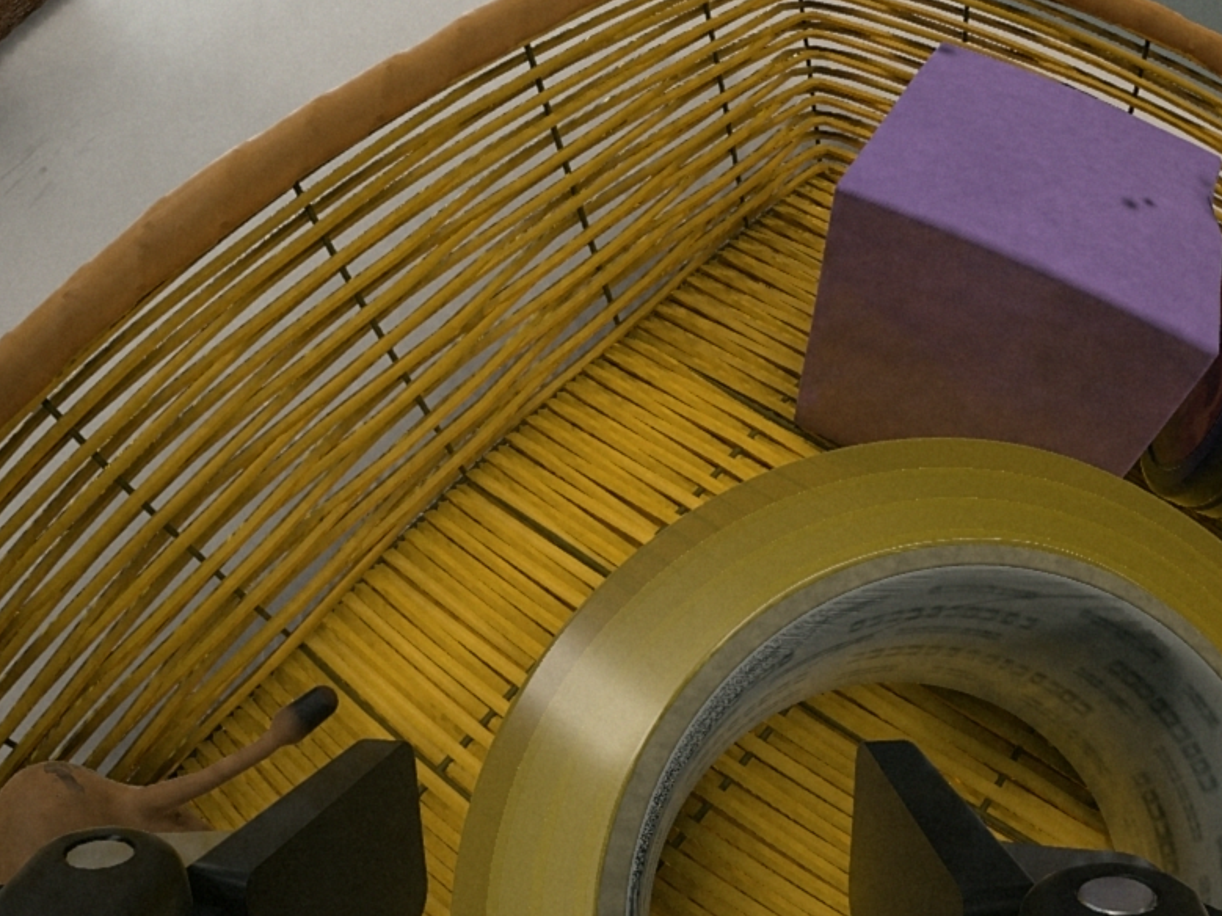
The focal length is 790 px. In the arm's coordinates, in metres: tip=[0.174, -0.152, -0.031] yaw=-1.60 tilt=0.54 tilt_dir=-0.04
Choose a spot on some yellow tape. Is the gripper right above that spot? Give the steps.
Yellow tape: pixel (1065, 612)
Going straight down, the gripper lands at: (647, 842)
Error right in the picture ≈ 0.054 m
Error up in the picture ≈ 0.023 m
Picture right, in the arm's axes = (cos(yaw), sin(yaw)) = (cos(-1.60), sin(-1.60)) = (-0.029, -1.000)
Picture up, in the arm's axes = (-sin(yaw), cos(yaw)) = (1.000, -0.029)
Move = error right × picture right + error up × picture up = 0.054 × (-0.029, -1.000) + 0.023 × (1.000, -0.029) = (0.021, -0.055) m
Target = tip + move = (0.174, -0.152) + (0.021, -0.055) = (0.195, -0.207) m
Distance to move = √(0.021² + (-0.055)²) = 0.059 m
Lined up (within 0.02 m)? 0.059 ≥ 0.02, so no
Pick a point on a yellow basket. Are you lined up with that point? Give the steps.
Yellow basket: pixel (582, 474)
Going straight down, the gripper lands at: (647, 842)
Error right in the picture ≈ -0.014 m
Error up in the picture ≈ 0.068 m
Picture right, in the arm's axes = (cos(yaw), sin(yaw)) = (cos(-1.60), sin(-1.60)) = (-0.029, -1.000)
Picture up, in the arm's axes = (-sin(yaw), cos(yaw)) = (1.000, -0.029)
Move = error right × picture right + error up × picture up = -0.014 × (-0.029, -1.000) + 0.068 × (1.000, -0.029) = (0.068, 0.012) m
Target = tip + move = (0.174, -0.152) + (0.068, 0.012) = (0.242, -0.140) m
Distance to move = √(0.068² + 0.012²) = 0.069 m
Lined up (within 0.02 m)? 0.069 ≥ 0.02, so no
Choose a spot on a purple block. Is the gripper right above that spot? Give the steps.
Purple block: pixel (967, 251)
Going straight down, the gripper lands at: (647, 842)
Error right in the picture ≈ 0.044 m
Error up in the picture ≈ 0.068 m
Picture right, in the arm's axes = (cos(yaw), sin(yaw)) = (cos(-1.60), sin(-1.60)) = (-0.029, -1.000)
Picture up, in the arm's axes = (-sin(yaw), cos(yaw)) = (1.000, -0.029)
Move = error right × picture right + error up × picture up = 0.044 × (-0.029, -1.000) + 0.068 × (1.000, -0.029) = (0.067, -0.046) m
Target = tip + move = (0.174, -0.152) + (0.067, -0.046) = (0.241, -0.198) m
Distance to move = √(0.067² + (-0.046)²) = 0.081 m
Lined up (within 0.02 m)? 0.081 ≥ 0.02, so no
